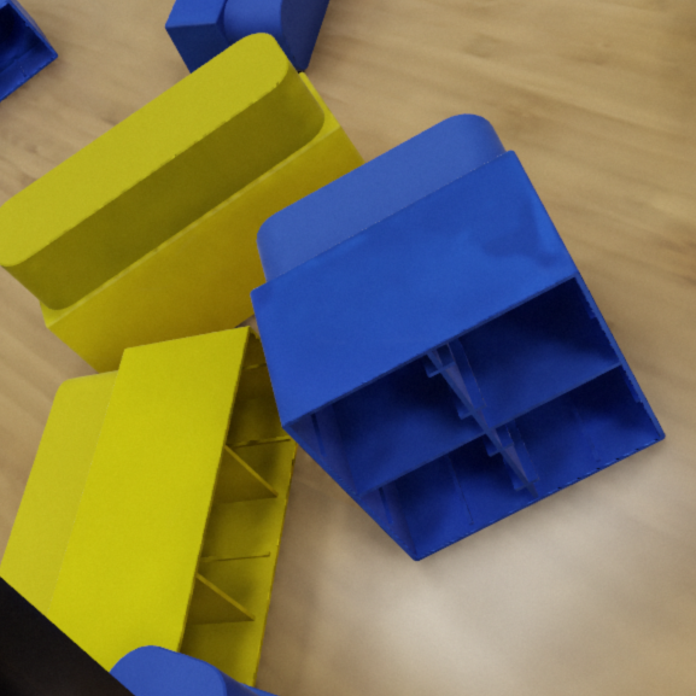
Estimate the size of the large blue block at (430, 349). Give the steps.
Real span ≈ 8.4 cm
Edge pixels: (339, 177), (517, 512)
Span in the image = sqrt((517 - 339)^2 + (512 - 177)^2) = 379 px
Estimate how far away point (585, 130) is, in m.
0.325
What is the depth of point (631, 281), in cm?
28.9
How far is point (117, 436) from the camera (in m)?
0.287
